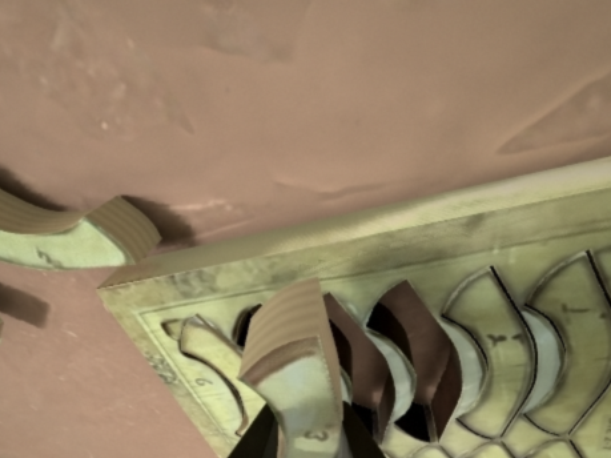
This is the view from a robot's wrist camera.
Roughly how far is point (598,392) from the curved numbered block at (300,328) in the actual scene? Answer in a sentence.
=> That's roughly 0.137 metres.
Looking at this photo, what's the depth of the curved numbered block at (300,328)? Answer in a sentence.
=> It's 0.071 metres away.
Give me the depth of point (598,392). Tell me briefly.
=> 0.128 metres from the camera.
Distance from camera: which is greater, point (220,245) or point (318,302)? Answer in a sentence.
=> Point (220,245) is deeper.
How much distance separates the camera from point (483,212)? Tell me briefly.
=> Roughly 0.098 metres.
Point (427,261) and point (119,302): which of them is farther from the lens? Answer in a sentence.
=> The more distant is point (119,302).
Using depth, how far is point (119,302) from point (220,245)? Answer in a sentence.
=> They're about 0.048 metres apart.
